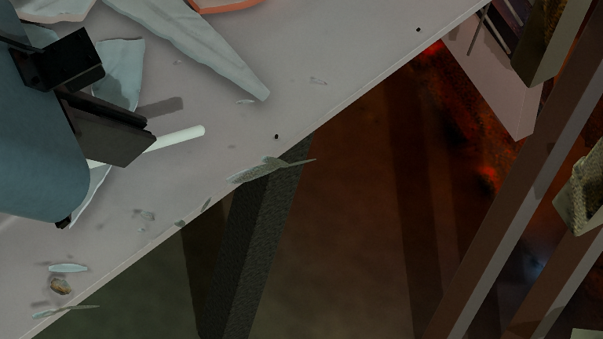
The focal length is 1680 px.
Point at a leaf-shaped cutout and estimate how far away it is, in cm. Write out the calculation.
Position in the image: (202, 38)
Endpoints: (182, 52), (203, 18)
Span in pixels = sqrt((203 - 182)^2 + (52 - 18)^2) = 40 px
True span: about 2.7 cm
Depth = focal length * true span / span in pixels = 1680 * 2.7 / 40 = 113.4 cm
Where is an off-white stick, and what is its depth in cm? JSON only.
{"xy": [187, 133], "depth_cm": 107.2}
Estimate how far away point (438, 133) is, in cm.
204.9
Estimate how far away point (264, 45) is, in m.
1.172
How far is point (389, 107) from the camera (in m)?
2.057
